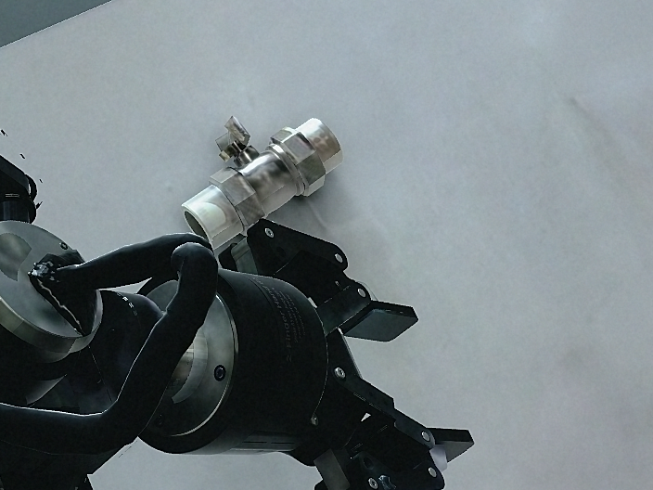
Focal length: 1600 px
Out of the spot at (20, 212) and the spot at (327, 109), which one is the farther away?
spot at (327, 109)

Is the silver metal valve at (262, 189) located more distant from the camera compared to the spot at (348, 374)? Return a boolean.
True

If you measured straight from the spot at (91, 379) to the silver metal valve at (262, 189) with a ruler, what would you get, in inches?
13.5

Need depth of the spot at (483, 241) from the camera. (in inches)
37.9

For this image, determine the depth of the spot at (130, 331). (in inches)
23.0

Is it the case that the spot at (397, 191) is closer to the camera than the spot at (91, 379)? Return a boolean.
False

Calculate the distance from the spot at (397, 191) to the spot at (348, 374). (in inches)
12.1

